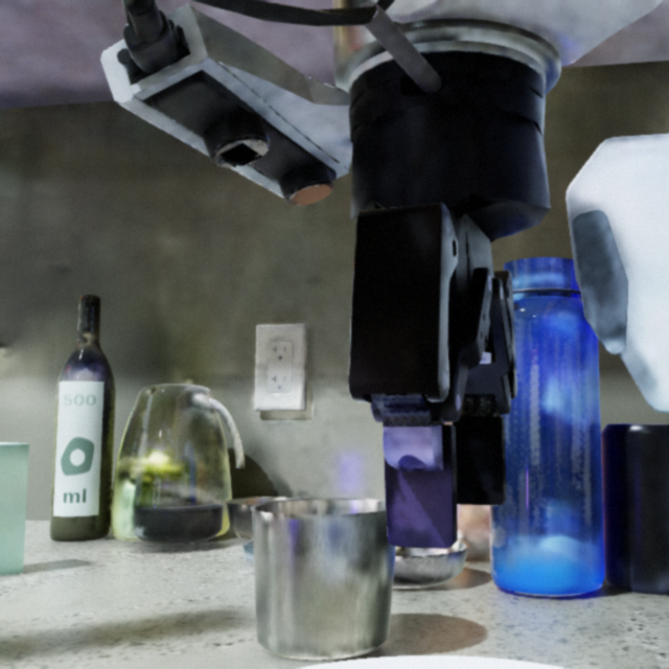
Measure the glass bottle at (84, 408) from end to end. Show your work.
Actual size ≈ 28.4 cm
Edge pixels: (79, 541), (89, 293)
Size in pixels = sqrt((89 - 79)^2 + (541 - 293)^2) = 248 px
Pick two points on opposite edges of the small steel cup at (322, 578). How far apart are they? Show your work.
Actual size ≈ 8.3 cm
Edge pixels: (255, 582), (393, 575)
Size in pixels = sqrt((393 - 255)^2 + (582 - 575)^2) = 138 px
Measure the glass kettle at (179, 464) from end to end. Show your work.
Actual size ≈ 18.3 cm
Edge pixels: (168, 543), (191, 384)
Size in pixels = sqrt((191 - 168)^2 + (543 - 384)^2) = 161 px
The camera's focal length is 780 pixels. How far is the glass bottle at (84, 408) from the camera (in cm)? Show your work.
Distance from the camera = focal length * actual size / size in pixels = 780 * 28.4 / 248 = 89.3 cm
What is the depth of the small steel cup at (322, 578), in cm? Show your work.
Distance from the camera = focal length * actual size / size in pixels = 780 * 8.3 / 138 = 46.9 cm
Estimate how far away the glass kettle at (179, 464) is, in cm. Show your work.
Distance from the camera = focal length * actual size / size in pixels = 780 * 18.3 / 161 = 88.7 cm
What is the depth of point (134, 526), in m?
0.870
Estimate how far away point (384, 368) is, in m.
0.220
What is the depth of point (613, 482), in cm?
63.5
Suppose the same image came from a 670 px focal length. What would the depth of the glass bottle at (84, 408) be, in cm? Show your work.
Distance from the camera = focal length * actual size / size in pixels = 670 * 28.4 / 248 = 76.7 cm
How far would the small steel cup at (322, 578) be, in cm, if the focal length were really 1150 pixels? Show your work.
Distance from the camera = focal length * actual size / size in pixels = 1150 * 8.3 / 138 = 69.2 cm
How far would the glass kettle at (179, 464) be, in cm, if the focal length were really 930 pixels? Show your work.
Distance from the camera = focal length * actual size / size in pixels = 930 * 18.3 / 161 = 105.7 cm
